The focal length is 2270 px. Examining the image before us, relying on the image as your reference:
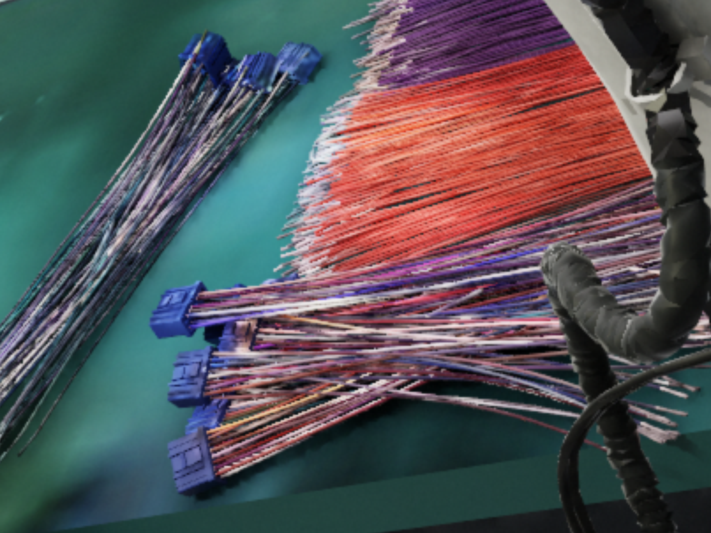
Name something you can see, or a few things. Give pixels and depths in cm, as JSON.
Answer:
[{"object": "wire harness", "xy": [302, 57], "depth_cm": 102.1}]

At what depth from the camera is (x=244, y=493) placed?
83.2cm

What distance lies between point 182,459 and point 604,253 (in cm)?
17.8

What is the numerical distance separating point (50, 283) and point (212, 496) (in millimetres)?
203

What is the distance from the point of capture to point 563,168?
33.31 inches

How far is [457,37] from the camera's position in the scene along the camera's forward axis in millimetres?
961

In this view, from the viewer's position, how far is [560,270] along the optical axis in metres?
0.501

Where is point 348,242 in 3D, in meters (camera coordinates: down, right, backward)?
(-0.009, -0.003, -0.899)

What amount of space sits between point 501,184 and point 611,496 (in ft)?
0.513

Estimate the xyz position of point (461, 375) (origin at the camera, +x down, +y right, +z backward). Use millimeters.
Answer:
(38, 37, -792)

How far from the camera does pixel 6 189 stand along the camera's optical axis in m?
1.126

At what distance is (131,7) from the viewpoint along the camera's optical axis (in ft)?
3.909

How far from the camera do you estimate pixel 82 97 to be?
1.149 m

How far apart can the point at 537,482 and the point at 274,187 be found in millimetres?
257

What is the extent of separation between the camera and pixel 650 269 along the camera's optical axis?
0.768 meters
